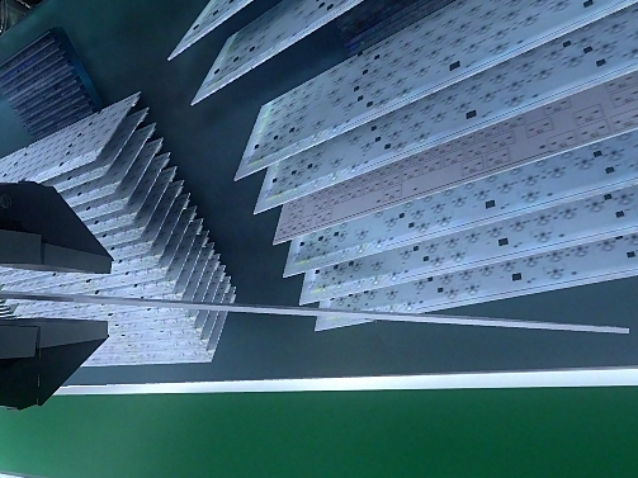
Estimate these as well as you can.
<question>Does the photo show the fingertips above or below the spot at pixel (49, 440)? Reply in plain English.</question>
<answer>In the photo, the fingertips are above the spot at pixel (49, 440).</answer>
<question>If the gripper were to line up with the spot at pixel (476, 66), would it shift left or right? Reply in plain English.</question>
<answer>I'd say right.</answer>
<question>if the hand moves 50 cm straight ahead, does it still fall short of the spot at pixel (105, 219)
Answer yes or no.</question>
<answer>No.</answer>
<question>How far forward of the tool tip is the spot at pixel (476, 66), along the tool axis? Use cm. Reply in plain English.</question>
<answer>15.0 cm.</answer>
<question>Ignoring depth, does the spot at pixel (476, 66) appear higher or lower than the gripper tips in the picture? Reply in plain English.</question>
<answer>In the picture, the spot at pixel (476, 66) appears higher than the gripper tips.</answer>
